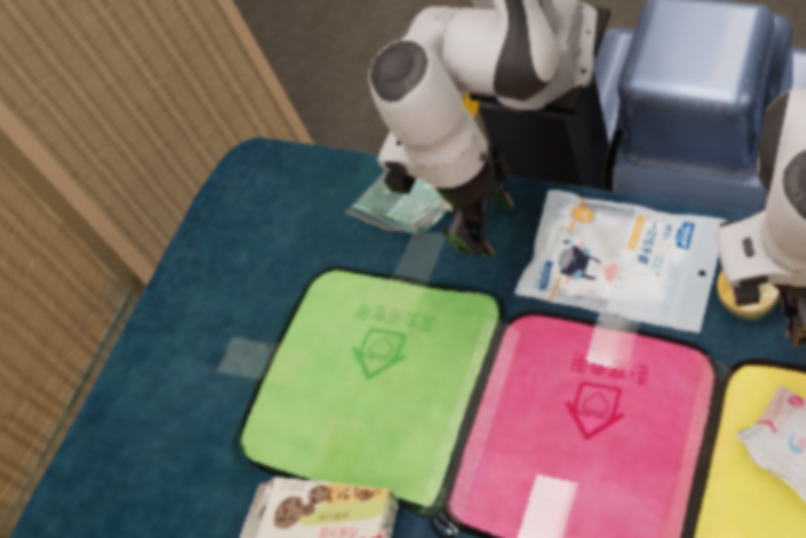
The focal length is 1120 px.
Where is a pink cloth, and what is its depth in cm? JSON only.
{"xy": [561, 449], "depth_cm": 136.4}
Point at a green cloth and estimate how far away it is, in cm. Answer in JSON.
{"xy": [363, 358], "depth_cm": 148.5}
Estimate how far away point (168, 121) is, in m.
2.033
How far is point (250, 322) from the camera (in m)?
1.552
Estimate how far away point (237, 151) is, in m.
1.742
